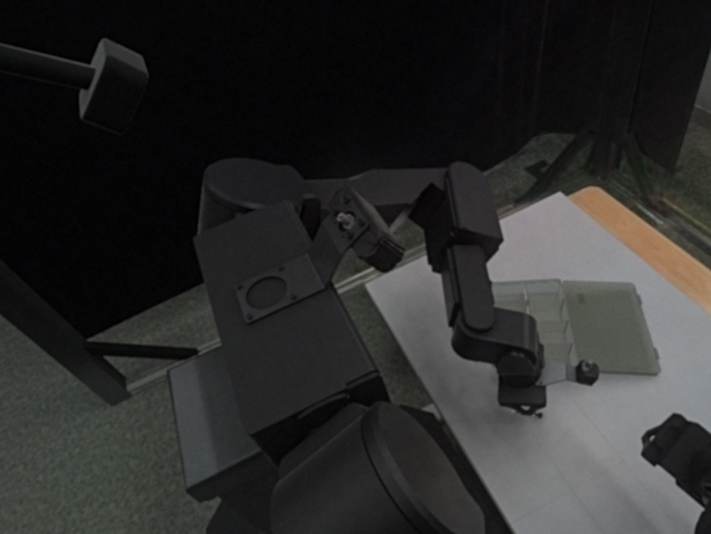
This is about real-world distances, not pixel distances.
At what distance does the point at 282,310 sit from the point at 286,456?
125mm

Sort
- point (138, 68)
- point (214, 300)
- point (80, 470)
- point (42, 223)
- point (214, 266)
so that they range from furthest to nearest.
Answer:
point (80, 470) > point (42, 223) > point (214, 266) > point (214, 300) > point (138, 68)

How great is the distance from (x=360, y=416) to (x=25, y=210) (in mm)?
1463

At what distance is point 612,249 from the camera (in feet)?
3.346

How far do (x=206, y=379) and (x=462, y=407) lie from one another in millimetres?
466

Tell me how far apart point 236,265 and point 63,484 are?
1.552 m

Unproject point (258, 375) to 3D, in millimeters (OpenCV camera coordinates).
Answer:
(-79, 89, 421)

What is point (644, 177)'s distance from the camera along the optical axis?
183.2 cm

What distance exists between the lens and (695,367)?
2.676ft

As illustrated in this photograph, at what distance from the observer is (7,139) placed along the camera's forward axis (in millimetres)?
1354

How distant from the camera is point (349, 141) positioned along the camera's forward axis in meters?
1.744

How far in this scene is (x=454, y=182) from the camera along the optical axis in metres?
0.795

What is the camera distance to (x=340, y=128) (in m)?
1.702

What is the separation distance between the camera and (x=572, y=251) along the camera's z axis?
1.039 metres

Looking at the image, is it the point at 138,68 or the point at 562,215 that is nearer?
the point at 138,68

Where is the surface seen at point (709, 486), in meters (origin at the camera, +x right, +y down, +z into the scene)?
(0.354, 0.219, 0.488)

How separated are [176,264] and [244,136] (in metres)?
0.533

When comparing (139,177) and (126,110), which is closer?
(126,110)

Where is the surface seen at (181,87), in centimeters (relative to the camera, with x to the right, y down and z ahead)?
(-47.1, -48.7, 143.3)

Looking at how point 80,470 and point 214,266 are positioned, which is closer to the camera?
point 214,266

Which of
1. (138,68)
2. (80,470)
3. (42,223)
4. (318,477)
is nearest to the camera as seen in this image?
(138,68)

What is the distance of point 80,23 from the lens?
1.235 meters

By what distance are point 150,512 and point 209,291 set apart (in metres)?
1.319
